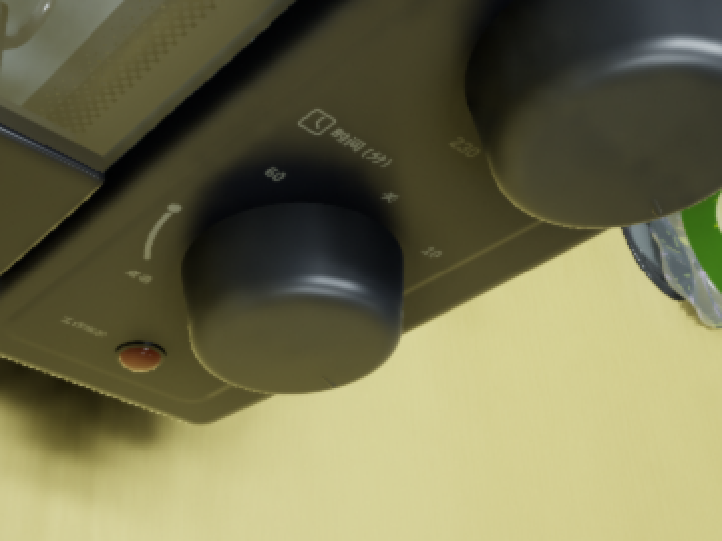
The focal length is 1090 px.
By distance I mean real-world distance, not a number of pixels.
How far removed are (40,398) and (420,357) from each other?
0.148 metres

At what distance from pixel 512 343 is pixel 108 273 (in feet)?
0.776

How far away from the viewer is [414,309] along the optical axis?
20.3cm

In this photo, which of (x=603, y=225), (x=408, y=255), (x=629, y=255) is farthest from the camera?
(x=629, y=255)

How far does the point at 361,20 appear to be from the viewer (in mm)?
144

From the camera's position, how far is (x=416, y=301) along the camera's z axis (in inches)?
7.91

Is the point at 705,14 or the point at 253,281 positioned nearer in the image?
the point at 705,14

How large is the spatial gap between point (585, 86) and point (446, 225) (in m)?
0.052

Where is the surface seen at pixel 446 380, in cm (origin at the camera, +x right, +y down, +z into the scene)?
(2.7, 3.6, 35.8)

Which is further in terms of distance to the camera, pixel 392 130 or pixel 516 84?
pixel 392 130

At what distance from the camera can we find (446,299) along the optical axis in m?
0.201

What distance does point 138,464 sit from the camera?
248 millimetres

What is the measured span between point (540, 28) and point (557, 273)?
1.055 ft

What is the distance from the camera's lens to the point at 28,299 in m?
0.191

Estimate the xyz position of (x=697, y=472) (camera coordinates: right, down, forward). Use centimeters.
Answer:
(13.5, 8.2, 46.0)

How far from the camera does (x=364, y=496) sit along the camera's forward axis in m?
0.302

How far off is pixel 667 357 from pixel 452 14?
1.231ft

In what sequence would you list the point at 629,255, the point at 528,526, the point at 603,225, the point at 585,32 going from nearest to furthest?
the point at 585,32 < the point at 603,225 < the point at 528,526 < the point at 629,255

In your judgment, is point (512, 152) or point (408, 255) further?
point (408, 255)

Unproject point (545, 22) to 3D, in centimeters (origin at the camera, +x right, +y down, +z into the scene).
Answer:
(2.2, -3.0, 13.8)

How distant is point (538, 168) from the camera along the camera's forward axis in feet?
0.474

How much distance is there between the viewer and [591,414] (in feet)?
1.373

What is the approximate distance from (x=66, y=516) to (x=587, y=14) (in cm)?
15.3
